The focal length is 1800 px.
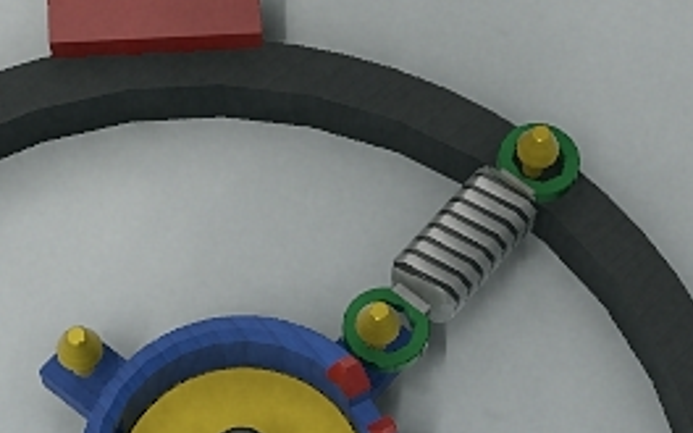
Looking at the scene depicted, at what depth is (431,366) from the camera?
387mm

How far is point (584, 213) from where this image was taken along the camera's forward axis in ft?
1.27

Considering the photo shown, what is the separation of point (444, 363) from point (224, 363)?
0.169 ft

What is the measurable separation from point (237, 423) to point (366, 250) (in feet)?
0.19

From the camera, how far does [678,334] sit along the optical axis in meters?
0.38

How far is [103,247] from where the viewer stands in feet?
1.30

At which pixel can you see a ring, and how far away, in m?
(177, 27), 0.400 m

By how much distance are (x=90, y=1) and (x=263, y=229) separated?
63 millimetres

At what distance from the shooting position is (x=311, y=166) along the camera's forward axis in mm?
409

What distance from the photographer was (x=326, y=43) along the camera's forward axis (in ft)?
1.39

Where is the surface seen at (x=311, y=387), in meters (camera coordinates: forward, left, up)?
(0.362, 0.007, -0.034)

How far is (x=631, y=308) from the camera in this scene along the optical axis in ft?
1.25

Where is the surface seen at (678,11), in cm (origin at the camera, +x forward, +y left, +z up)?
(43.2, -8.0, 4.9)

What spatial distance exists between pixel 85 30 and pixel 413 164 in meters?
0.08

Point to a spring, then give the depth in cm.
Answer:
(476, 206), 37.9 cm

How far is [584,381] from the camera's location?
0.39 m
